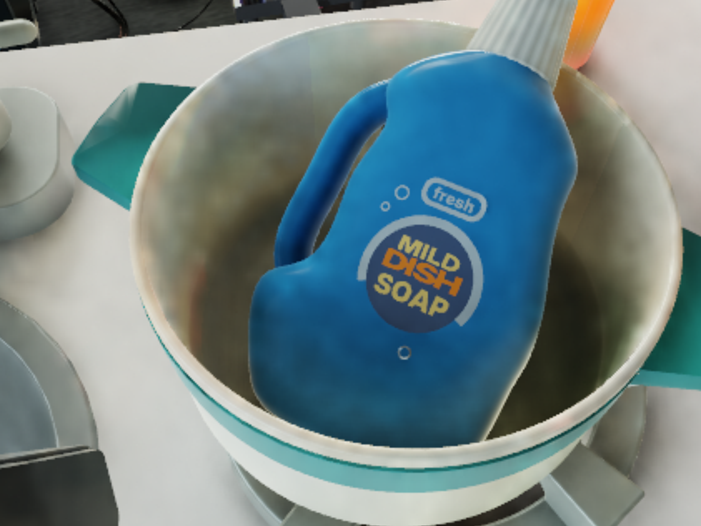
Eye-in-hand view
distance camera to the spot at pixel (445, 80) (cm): 18
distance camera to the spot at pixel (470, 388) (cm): 18
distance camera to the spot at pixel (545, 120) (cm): 18
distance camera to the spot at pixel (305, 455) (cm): 15
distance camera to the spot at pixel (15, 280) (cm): 27
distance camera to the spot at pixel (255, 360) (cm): 19
